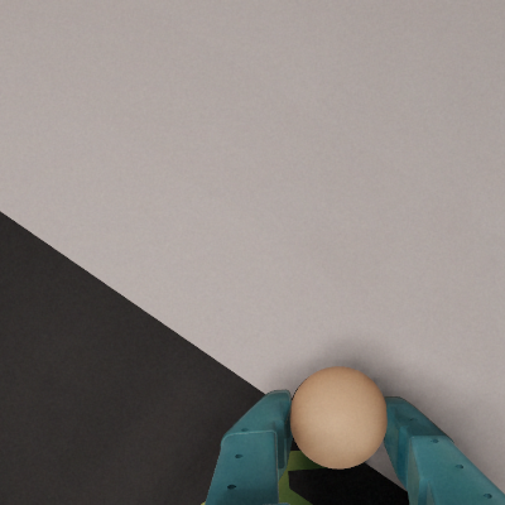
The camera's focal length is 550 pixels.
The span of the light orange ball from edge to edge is 2.4cm.
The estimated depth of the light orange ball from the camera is 13.1cm.
